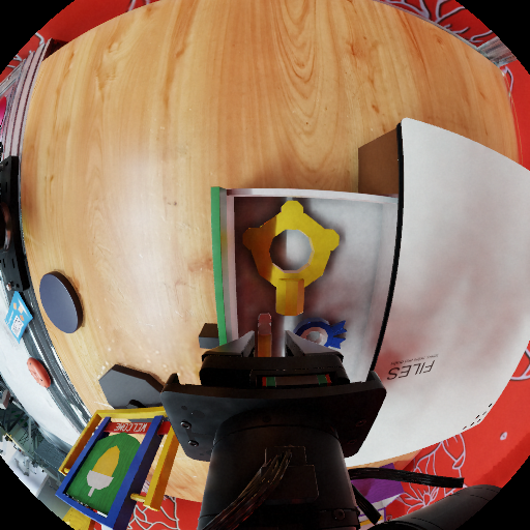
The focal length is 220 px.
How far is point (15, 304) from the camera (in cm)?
19.7
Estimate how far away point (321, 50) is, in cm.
13.5
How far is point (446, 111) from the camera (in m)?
0.144
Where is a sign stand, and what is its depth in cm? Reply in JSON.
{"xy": [133, 393], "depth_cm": 22.2}
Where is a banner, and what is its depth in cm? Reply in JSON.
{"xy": [136, 425], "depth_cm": 19.3}
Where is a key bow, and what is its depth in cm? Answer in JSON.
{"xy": [257, 239], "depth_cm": 16.0}
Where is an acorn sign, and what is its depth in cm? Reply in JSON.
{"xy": [104, 455], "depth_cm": 14.3}
